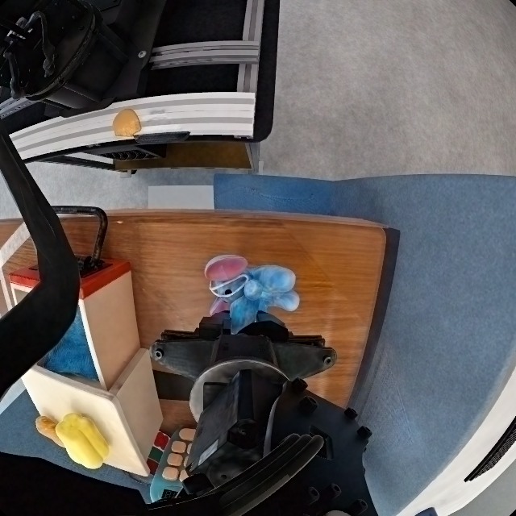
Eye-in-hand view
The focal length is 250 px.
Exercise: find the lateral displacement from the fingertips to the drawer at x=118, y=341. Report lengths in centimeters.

Left: 12.8 cm.

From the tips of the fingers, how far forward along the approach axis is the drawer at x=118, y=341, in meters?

0.021 m.

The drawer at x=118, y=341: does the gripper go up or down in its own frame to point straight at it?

Down.

